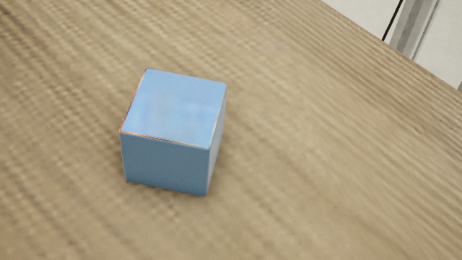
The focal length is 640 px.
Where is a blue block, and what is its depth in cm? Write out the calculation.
Position in the image: (157, 134)
Edges: (159, 187), (182, 74)
Size in pixels = sqrt((182 - 159)**2 + (187 - 74)**2) = 115 px
Actual size ~ 4.0 cm
Distance from the camera = focal length * actual size / size in pixels = 640 * 4.0 / 115 = 22.3 cm
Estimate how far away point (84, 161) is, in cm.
23.0
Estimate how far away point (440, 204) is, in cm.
23.0
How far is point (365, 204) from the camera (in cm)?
22.8
